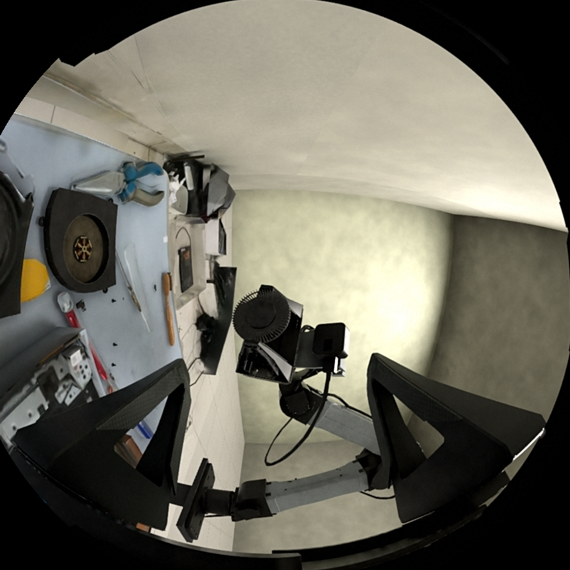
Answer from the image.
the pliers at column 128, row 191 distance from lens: 18.2 cm
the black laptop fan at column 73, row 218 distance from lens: 11.2 cm
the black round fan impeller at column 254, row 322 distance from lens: 20.8 cm
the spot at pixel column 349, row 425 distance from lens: 32.0 cm
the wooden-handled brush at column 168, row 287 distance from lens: 30.5 cm
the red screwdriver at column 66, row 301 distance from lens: 11.0 cm
